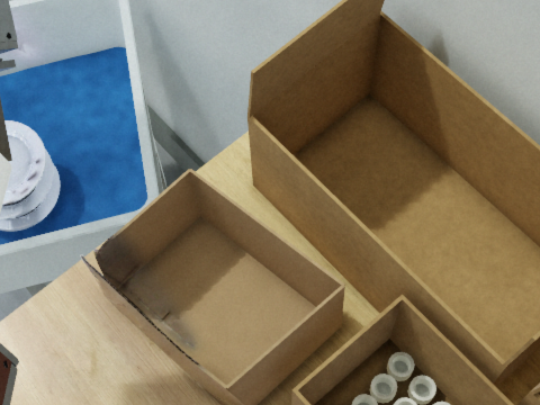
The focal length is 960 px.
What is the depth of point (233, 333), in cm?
82.1
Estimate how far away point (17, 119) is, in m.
1.391
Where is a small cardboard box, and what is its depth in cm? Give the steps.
Pixel: (217, 277)
Edge pixels: (139, 212), (302, 362)
Apparent size = sqrt((302 - 139)^2 + (362 - 212)^2) = 222 px
Actual size: about 18.0 cm
Depth = focal length * actual size / apparent size = 960 * 18.0 / 222 = 77.8 cm
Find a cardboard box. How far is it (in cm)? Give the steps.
Pixel: (380, 195)
Edge pixels: (349, 282), (493, 106)
Apparent size = sqrt((493 - 349)^2 + (282 - 106)^2) = 227 px
Actual size: about 18.4 cm
Depth = focal length * actual size / apparent size = 960 * 18.4 / 227 = 77.8 cm
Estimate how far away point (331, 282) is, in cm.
73.4
